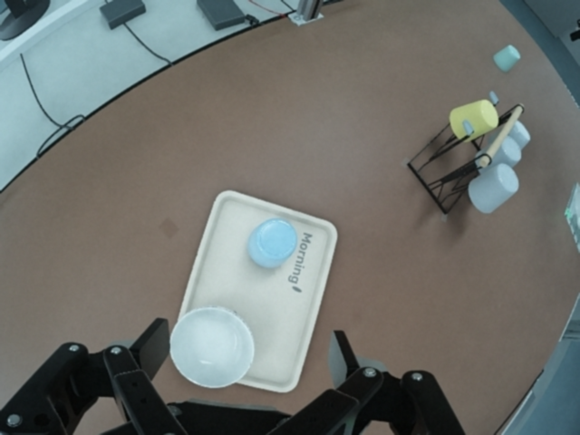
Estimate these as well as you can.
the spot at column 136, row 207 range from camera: 17.8 in
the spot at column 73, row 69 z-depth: 19.0 in
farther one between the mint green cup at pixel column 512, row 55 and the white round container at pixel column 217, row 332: the mint green cup
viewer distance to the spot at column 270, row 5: 23.9 in
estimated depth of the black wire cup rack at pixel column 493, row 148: 15.7 in
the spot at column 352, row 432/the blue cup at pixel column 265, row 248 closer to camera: the spot at column 352, row 432
